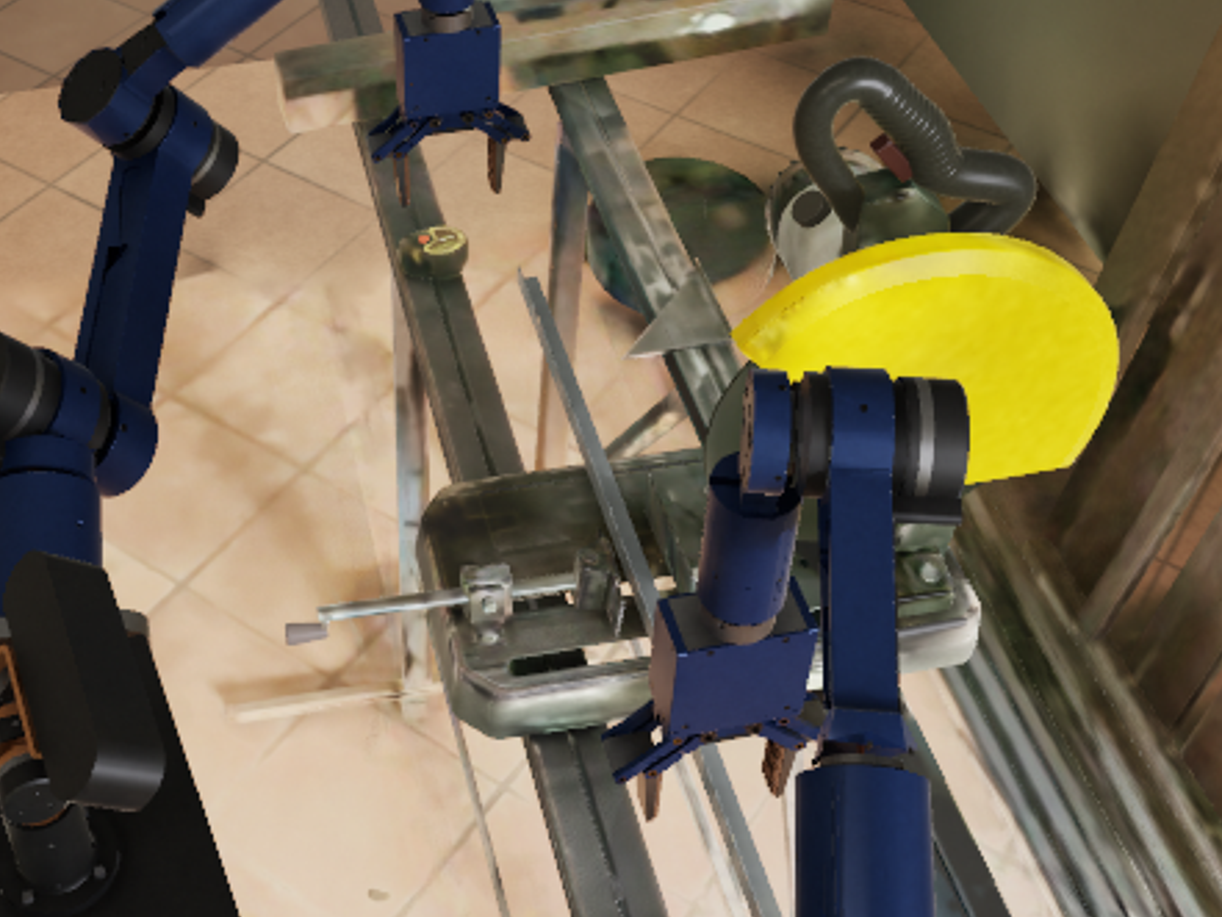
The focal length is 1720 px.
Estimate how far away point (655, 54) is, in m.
2.118
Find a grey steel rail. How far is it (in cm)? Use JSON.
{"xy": [613, 156], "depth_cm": 201.1}
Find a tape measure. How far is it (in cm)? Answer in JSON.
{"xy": [450, 259], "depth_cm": 183.9}
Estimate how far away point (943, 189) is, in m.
1.250
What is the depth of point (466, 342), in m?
1.781
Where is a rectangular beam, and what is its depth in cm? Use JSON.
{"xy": [647, 40], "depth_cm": 210.0}
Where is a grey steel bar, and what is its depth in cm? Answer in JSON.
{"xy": [647, 599], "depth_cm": 144.7}
